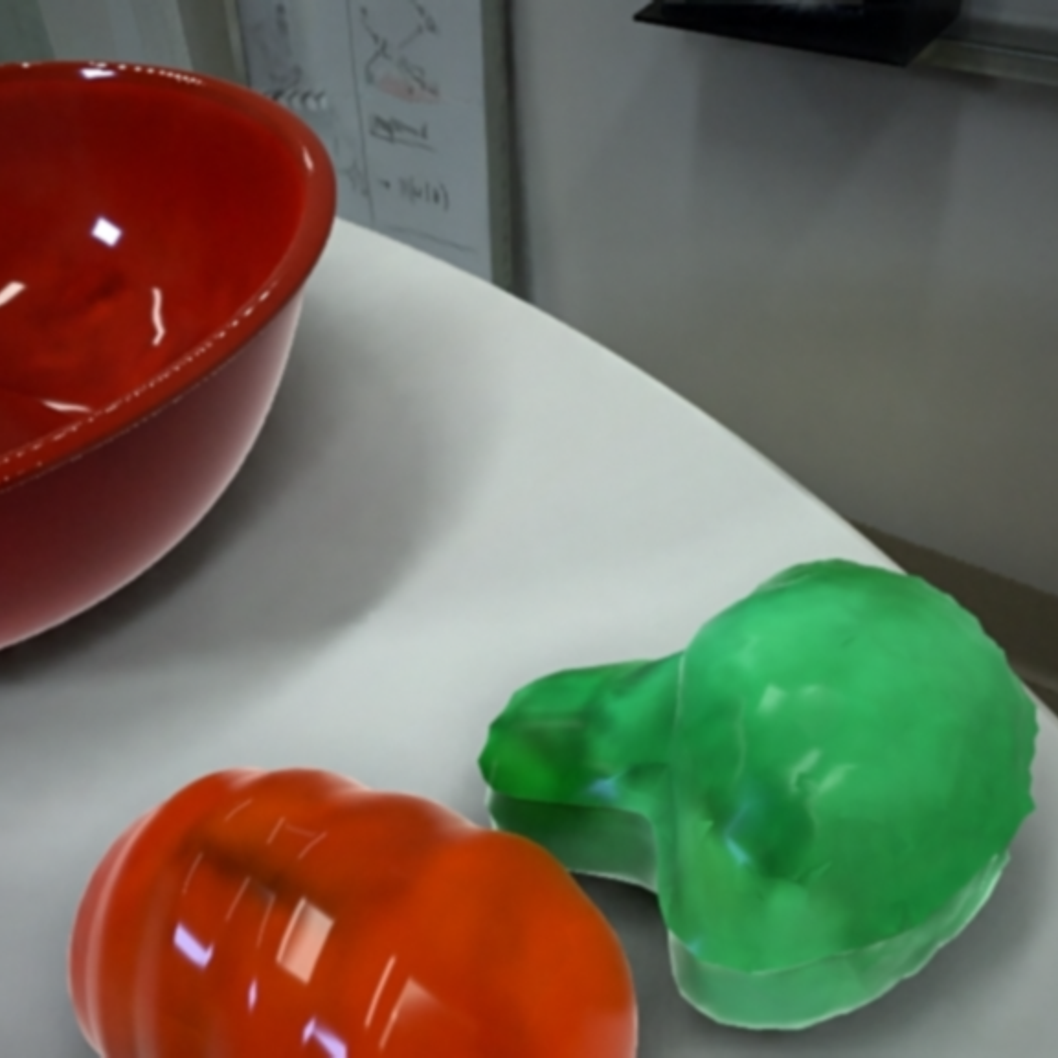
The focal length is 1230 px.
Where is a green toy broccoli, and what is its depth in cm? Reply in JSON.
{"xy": [783, 889], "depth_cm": 12.0}
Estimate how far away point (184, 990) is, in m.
0.12
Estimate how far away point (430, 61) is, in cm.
112.3
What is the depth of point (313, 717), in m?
0.19
